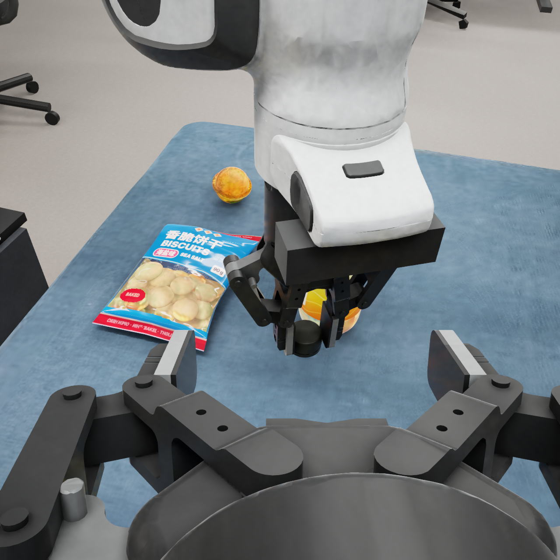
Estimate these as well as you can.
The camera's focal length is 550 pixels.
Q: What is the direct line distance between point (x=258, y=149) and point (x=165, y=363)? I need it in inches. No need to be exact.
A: roughly 7 in
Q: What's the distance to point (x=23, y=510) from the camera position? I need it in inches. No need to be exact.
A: I'd say 4 in.
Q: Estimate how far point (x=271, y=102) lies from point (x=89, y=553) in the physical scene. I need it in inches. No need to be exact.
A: Somewhere around 9 in.
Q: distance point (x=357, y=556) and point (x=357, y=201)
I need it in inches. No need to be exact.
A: It comes to 9 in.
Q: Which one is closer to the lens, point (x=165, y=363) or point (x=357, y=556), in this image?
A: It's point (x=357, y=556).
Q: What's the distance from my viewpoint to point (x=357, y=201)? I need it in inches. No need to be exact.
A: Maybe 11 in.
